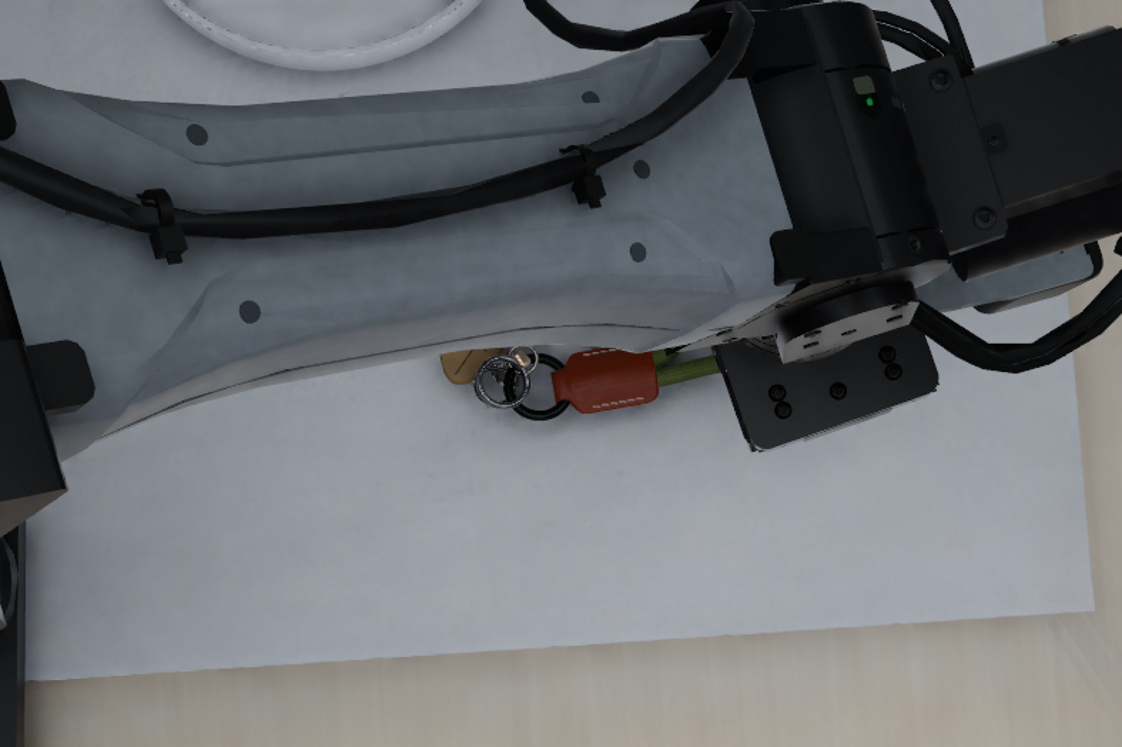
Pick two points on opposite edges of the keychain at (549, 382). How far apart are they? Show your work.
True size ≈ 8.9 cm
Opposite edges: (452, 382), (680, 382)
Size in pixels = 680 − 452 = 228 px
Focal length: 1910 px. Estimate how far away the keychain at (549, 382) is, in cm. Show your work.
Depth = focal length × true size / size in pixels = 1910 × 8.9 / 228 = 74.6 cm
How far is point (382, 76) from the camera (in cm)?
75.5
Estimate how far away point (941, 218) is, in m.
0.500
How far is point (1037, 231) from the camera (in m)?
0.526
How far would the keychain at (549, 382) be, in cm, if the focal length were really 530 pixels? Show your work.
Depth = focal length × true size / size in pixels = 530 × 8.9 / 228 = 20.7 cm
